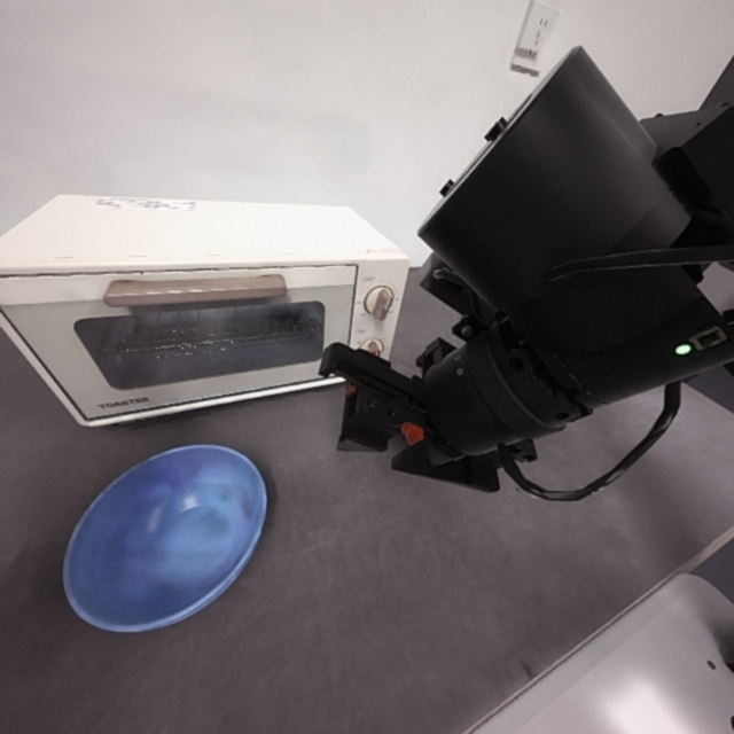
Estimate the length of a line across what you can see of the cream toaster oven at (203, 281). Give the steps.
Actual span ≈ 26.1 cm
Edges: (198, 411), (207, 200)
Apparent span = √((207 - 198)² + (411 - 200)²) = 211 px
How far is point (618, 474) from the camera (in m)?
0.127
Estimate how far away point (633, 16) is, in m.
0.654
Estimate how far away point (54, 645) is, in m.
0.211
